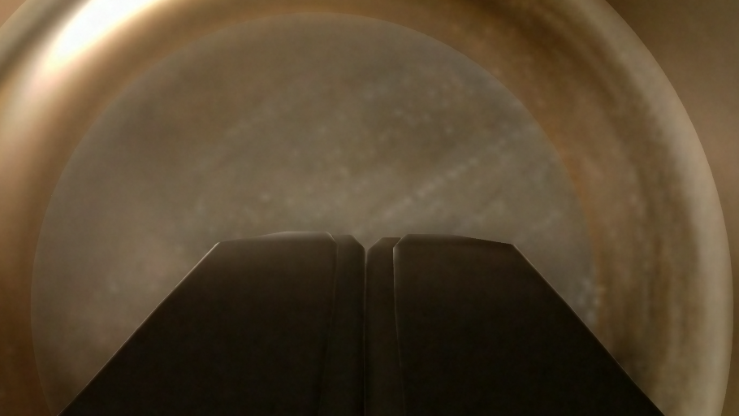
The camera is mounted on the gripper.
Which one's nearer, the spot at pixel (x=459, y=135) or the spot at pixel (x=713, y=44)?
the spot at pixel (x=713, y=44)
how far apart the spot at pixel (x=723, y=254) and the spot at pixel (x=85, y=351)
3.4 inches
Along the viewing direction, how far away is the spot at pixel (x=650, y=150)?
4.4 inches
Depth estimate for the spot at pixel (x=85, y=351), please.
4.9 inches
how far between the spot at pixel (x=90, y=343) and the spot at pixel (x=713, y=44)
3.5 inches
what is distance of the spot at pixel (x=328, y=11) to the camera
4.9 inches
